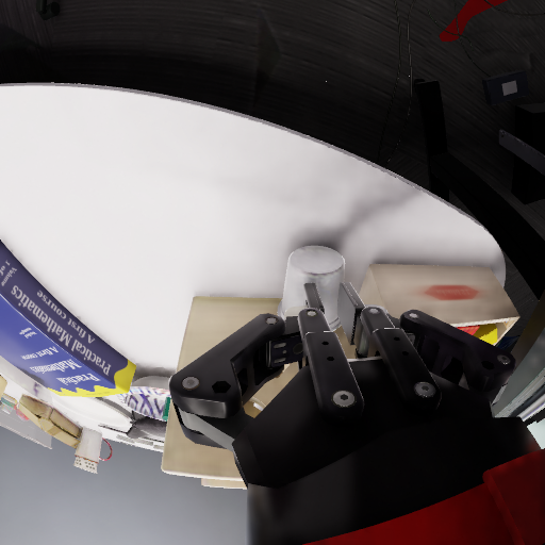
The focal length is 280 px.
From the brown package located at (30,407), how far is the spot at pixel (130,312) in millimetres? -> 704 mm.
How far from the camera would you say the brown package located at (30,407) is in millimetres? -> 525 mm.
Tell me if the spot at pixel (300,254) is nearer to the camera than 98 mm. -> Nope.
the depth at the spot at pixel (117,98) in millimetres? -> 120 mm.
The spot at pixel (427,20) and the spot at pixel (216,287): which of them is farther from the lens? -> The spot at pixel (427,20).
